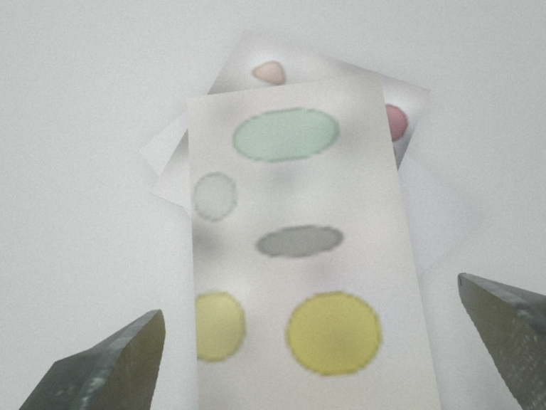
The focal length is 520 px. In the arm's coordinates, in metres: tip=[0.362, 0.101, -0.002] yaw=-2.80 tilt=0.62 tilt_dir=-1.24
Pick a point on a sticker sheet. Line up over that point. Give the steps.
Sticker sheet: pixel (335, 206)
Going straight down, the gripper lands at: (308, 313)
Error right in the image ≈ 0.014 m
Error up in the image ≈ 0.033 m
Image right, in the arm's axes = (cos(yaw), sin(yaw)) = (cos(-2.80), sin(-2.80)) = (-0.942, -0.335)
Image up, in the arm's axes = (-sin(yaw), cos(yaw)) = (0.335, -0.942)
Move = error right × image right + error up × image up = 0.014 × (-0.942, -0.335) + 0.033 × (0.335, -0.942) = (-0.002, -0.036) m
Goal = tip + move = (0.362, 0.101) + (-0.002, -0.036) = (0.360, 0.065) m
Length of the move = √((-0.002)² + (-0.036)²) = 0.036 m
Already lined up (within 0.02 m)? 0.036 ≥ 0.02, so no
